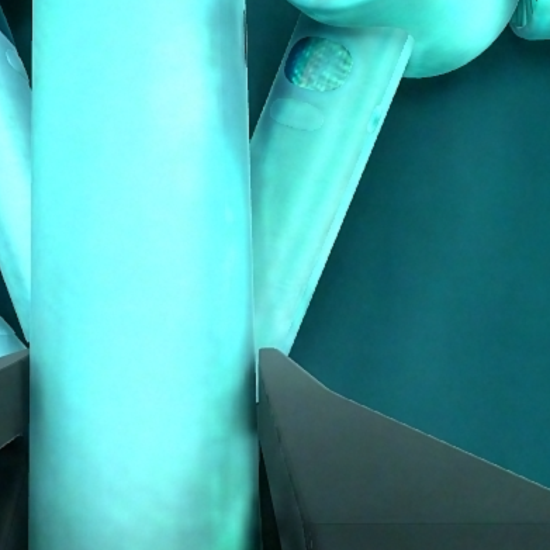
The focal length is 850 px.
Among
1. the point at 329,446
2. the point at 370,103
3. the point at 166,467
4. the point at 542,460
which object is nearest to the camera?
the point at 329,446

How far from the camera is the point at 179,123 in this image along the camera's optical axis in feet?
0.370

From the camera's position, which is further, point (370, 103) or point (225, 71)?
point (370, 103)

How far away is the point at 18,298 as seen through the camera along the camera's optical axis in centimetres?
21.6

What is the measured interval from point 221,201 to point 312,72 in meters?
0.110

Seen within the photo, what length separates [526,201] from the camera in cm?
25.1

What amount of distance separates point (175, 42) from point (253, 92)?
0.143 meters

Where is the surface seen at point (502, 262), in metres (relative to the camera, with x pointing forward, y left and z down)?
(0.249, -0.067, -0.004)

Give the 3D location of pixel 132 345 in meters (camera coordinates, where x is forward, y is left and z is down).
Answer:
(0.108, 0.018, 0.009)

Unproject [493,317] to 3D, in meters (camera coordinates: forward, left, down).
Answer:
(0.246, -0.063, 0.012)

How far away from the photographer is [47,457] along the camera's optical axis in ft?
0.355

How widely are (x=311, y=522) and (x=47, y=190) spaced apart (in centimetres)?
7.6

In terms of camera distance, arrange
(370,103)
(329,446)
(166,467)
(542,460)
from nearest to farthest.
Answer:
(329,446), (166,467), (370,103), (542,460)

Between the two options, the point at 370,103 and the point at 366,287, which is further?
the point at 366,287

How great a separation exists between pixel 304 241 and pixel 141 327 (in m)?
0.109

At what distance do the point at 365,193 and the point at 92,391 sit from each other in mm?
157

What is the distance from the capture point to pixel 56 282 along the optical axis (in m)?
0.111

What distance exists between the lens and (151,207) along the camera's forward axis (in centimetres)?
11.1

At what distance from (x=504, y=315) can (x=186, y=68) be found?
6.25 inches

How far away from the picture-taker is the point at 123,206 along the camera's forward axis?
111 millimetres

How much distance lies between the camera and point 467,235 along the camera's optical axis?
9.83 inches

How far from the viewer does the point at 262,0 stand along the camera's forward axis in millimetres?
260

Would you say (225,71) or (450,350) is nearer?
(225,71)
